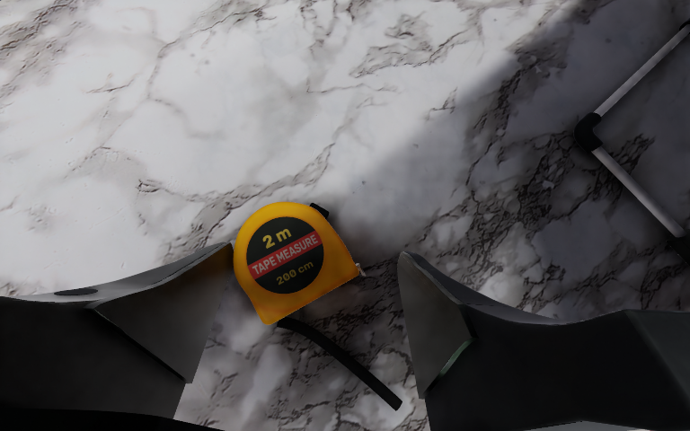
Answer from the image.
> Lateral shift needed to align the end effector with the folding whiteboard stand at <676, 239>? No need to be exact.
23 centimetres to the right
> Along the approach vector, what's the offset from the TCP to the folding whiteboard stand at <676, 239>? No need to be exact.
3 centimetres
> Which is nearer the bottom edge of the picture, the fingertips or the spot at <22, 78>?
The fingertips
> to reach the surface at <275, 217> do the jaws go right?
Nope
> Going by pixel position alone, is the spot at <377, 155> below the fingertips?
Nope
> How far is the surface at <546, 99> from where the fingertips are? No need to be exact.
20 centimetres
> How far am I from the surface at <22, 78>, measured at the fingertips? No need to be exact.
22 centimetres
